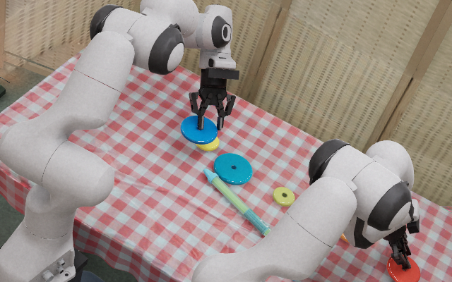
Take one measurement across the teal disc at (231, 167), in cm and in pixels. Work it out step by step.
Physical size ≈ 11.7 cm
Endpoints: (219, 155), (246, 182)
Size in the image = sqrt((246 - 219)^2 + (182 - 155)^2) = 38 px
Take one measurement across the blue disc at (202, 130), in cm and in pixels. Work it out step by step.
Physical size ≈ 10.7 cm
Endpoints: (180, 130), (217, 130)
Size in the image = 217 - 180 = 37 px
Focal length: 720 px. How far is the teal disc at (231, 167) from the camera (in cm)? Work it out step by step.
Depth = focal length * physical size / size in the image = 720 * 11.7 / 38 = 221.7 cm
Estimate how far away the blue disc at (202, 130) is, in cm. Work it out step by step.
Depth = focal length * physical size / size in the image = 720 * 10.7 / 37 = 208.2 cm
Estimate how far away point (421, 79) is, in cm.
229.1
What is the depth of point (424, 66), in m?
2.257
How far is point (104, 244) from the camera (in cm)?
188.4
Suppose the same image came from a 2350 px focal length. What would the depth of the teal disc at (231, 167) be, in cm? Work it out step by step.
Depth = focal length * physical size / size in the image = 2350 * 11.7 / 38 = 723.6 cm
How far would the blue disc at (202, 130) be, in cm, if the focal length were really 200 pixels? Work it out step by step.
Depth = focal length * physical size / size in the image = 200 * 10.7 / 37 = 57.8 cm
